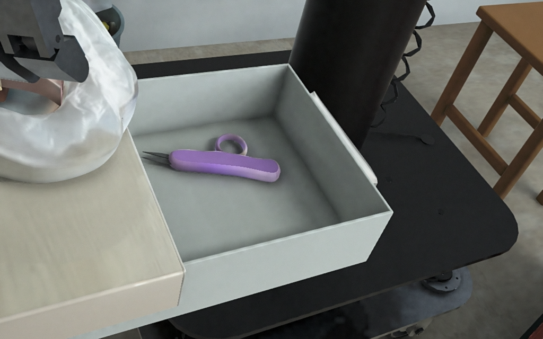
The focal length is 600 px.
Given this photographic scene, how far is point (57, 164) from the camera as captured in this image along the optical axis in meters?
0.36

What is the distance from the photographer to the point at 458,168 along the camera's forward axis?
1.09m

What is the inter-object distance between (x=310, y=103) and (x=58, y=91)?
0.826ft

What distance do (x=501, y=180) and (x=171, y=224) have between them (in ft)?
3.85

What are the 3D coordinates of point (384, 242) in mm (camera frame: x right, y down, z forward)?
(176, 113, 927)

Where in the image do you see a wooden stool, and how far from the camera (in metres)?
(525, 38), 1.368 metres

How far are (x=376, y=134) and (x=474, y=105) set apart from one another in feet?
3.23

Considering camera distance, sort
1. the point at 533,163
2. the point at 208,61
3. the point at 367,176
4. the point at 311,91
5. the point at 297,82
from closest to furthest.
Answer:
the point at 367,176
the point at 297,82
the point at 311,91
the point at 208,61
the point at 533,163

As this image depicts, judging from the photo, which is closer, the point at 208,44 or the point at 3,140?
the point at 3,140

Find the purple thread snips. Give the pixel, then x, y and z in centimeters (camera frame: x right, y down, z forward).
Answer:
(238, 167), at (-3.1, -0.2, 56.2)

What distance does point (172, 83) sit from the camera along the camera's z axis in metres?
0.55

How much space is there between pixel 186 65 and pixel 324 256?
719mm

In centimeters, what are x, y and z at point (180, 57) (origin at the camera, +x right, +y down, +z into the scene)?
(-27.5, -33.8, 180.0)

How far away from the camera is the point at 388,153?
1.08m

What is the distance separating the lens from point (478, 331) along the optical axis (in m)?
1.34

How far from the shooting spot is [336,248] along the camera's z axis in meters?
0.49

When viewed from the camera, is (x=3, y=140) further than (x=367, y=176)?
No

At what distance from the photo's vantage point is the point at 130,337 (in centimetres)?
115.7

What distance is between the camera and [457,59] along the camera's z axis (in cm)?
213.8
